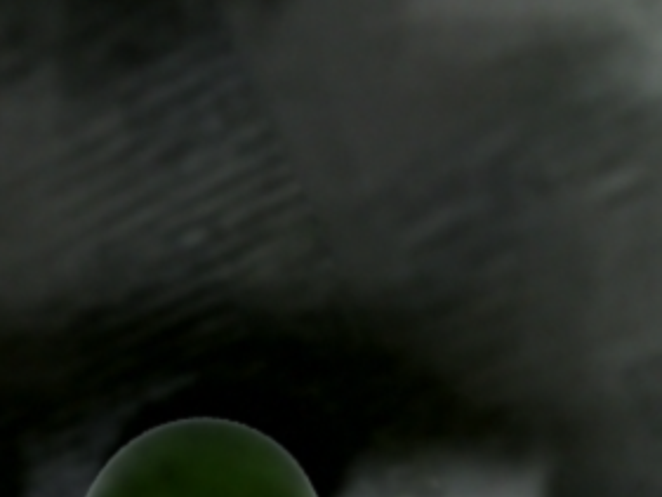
From where this photo was taken, how far away is pixel [554, 118]? Measure in cm. Round it. Reply in plain English.
Pixel [554, 118] sits about 8 centimeters away.
How far away from the viewer does pixel [486, 257] sit? Measure in cm. Round it. Reply in plain English.
Pixel [486, 257] sits about 9 centimeters away.
What's the depth to pixel [135, 215]? Measure in cm. Round it. Reply in plain English.
It's 8 centimeters away.
